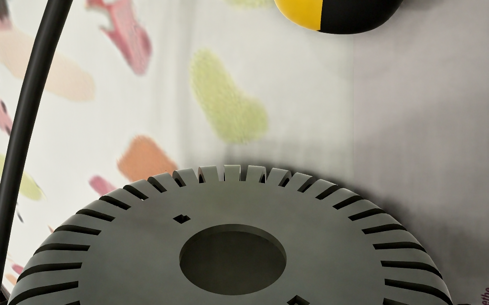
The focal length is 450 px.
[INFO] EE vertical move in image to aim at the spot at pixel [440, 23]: up
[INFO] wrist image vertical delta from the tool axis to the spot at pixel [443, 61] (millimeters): 58 up
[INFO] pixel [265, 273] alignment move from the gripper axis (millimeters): 9 right, 21 down
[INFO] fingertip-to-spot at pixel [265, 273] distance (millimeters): 48
